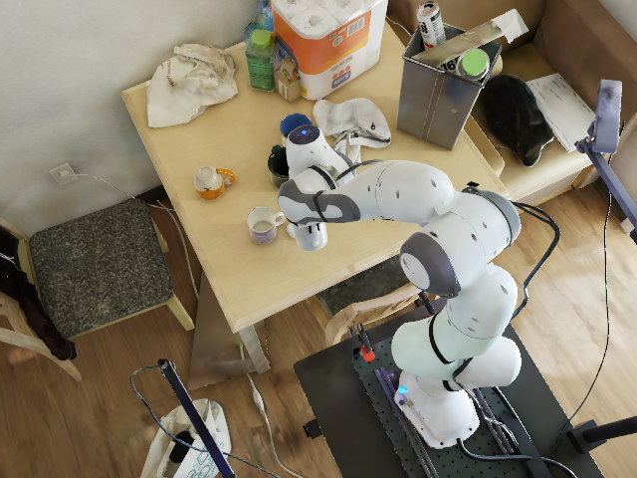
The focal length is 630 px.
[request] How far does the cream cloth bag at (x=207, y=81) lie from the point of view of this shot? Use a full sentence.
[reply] The camera is separated from the cream cloth bag at (x=207, y=81) by 194 cm.
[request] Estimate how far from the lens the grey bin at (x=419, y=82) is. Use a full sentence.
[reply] The grey bin at (x=419, y=82) lies at roughly 170 cm from the camera.
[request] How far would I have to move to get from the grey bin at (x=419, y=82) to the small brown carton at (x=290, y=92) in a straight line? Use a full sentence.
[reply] The Euclidean distance from the grey bin at (x=419, y=82) to the small brown carton at (x=290, y=92) measures 43 cm.
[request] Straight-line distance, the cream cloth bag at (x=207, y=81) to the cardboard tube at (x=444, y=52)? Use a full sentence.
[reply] Measured in 3D, the distance from the cream cloth bag at (x=207, y=81) to the cardboard tube at (x=444, y=52) is 73 cm.
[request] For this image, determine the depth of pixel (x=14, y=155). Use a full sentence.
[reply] From the lens, pixel (x=14, y=155) is about 207 cm away.
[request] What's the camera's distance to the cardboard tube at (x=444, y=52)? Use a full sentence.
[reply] The cardboard tube at (x=444, y=52) has a depth from the camera of 164 cm.
